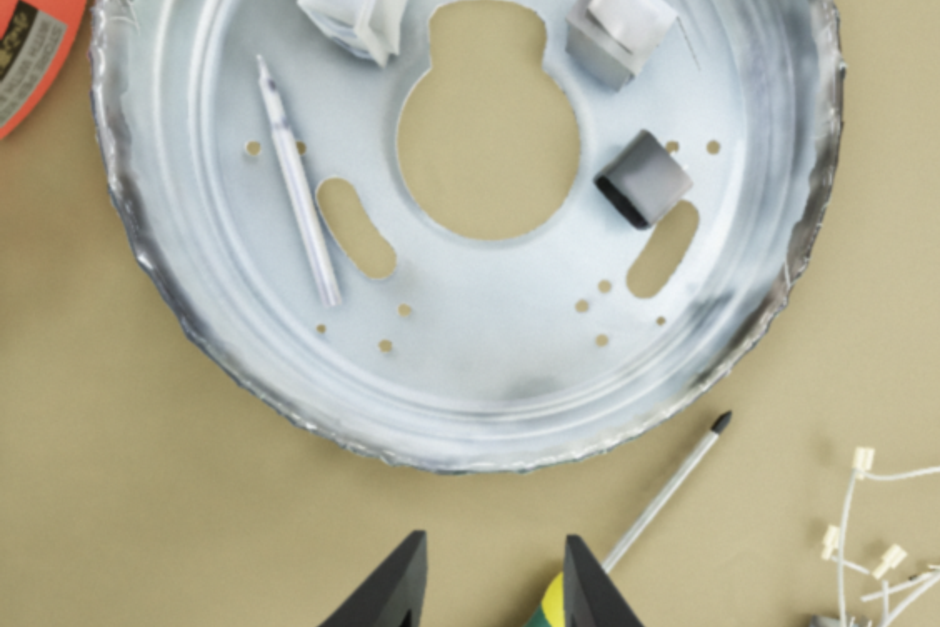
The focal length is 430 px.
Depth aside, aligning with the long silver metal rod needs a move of 7.8 centimetres to the left and 8.2 centimetres up.
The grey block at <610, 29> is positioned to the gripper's right.
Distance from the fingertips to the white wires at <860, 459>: 16.9 centimetres.
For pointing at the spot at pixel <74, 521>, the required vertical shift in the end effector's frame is down.
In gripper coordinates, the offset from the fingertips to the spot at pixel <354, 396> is 6.1 centimetres to the left, 0.1 centimetres up and 7.7 centimetres forward.
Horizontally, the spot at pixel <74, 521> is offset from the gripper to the left.
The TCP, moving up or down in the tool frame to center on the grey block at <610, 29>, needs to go 13.0 centimetres up.
